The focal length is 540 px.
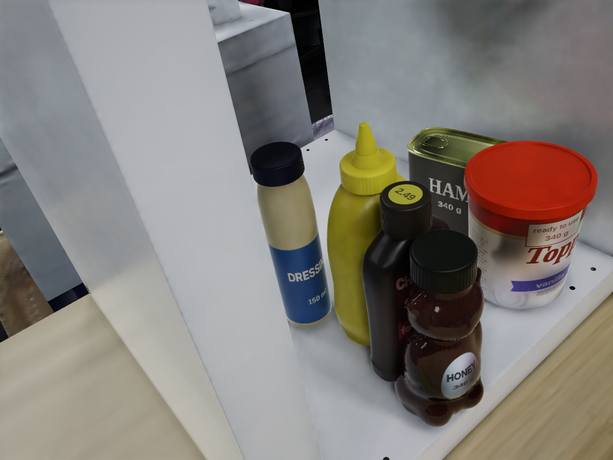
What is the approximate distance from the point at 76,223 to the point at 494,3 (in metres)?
0.372

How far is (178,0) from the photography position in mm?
134

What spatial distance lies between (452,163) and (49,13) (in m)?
0.409

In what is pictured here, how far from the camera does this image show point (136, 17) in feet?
0.426

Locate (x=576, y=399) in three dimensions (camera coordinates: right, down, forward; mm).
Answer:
(212, 133, 426)

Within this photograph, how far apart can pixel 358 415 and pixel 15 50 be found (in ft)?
1.064

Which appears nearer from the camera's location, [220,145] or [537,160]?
[220,145]

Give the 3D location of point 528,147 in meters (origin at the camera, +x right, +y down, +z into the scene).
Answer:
(0.180, -0.067, 0.440)

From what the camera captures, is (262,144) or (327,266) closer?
(327,266)

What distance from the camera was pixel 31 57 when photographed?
16.5 centimetres

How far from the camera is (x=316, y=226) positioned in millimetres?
421

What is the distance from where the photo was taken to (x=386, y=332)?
37.7 cm

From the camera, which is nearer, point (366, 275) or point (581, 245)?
point (366, 275)

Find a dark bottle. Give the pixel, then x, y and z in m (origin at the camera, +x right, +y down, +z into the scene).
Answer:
(437, 378), at (0.085, 0.096, 0.351)

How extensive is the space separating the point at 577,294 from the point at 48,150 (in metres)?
0.415

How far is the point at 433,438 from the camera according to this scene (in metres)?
0.379

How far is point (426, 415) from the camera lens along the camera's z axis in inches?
14.61

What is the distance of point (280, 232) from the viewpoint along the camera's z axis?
15.87 inches
